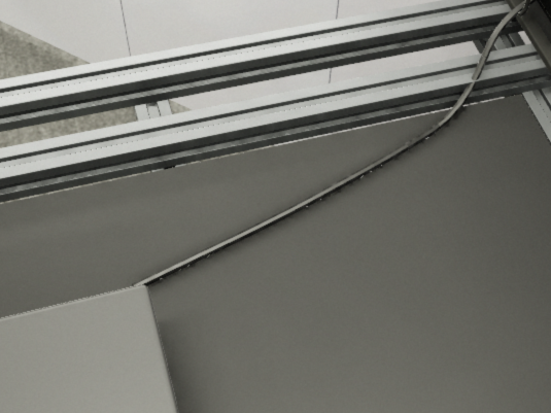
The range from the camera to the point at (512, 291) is 0.631 m.
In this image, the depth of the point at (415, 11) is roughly 0.766 m.
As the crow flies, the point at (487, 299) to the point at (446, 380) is 0.077 m.
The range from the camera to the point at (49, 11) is 1.641 m.
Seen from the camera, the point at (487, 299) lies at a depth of 0.627 m.
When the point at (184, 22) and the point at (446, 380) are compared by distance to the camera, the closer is the point at (446, 380).
